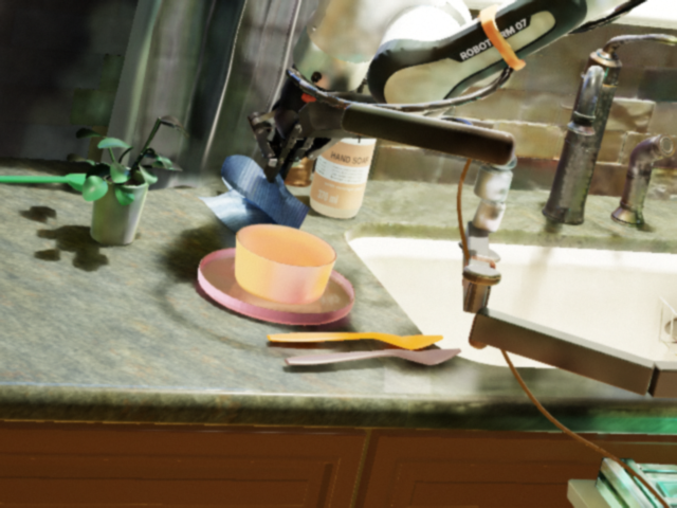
[request] The orange utensil located at (418, 342) — depth?
[reply] 2.52 m
[request] The point at (437, 293) — depth?
[reply] 2.92 m
[request] The green leafy plant located at (116, 221) — depth?
[reply] 2.61 m
[request] The orange bowl located at (292, 256) — depth?
[reply] 2.63 m
[request] The faucet located at (572, 161) — depth?
[reply] 2.98 m
[request] The point at (284, 107) — depth?
[reply] 2.64 m
[request] Quick one: depth of the point at (394, 1)?
[reply] 2.53 m
